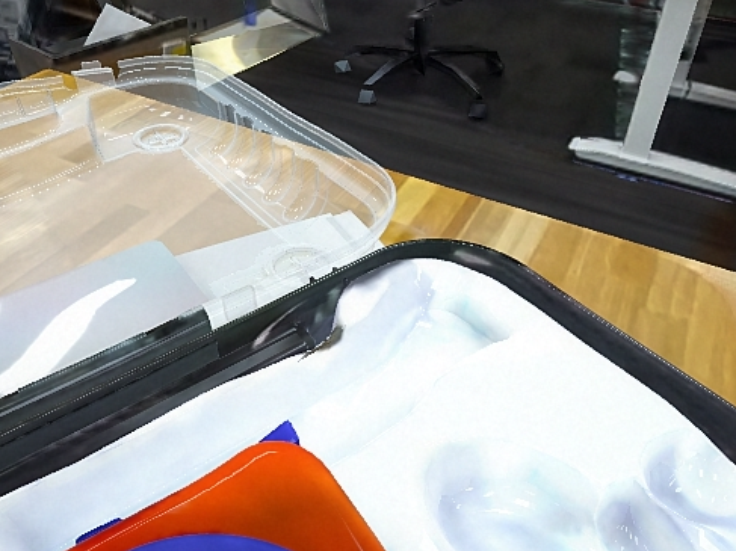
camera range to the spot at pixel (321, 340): 23.8cm
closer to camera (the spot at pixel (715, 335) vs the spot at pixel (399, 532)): the spot at pixel (399, 532)
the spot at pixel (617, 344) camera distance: 21.3cm
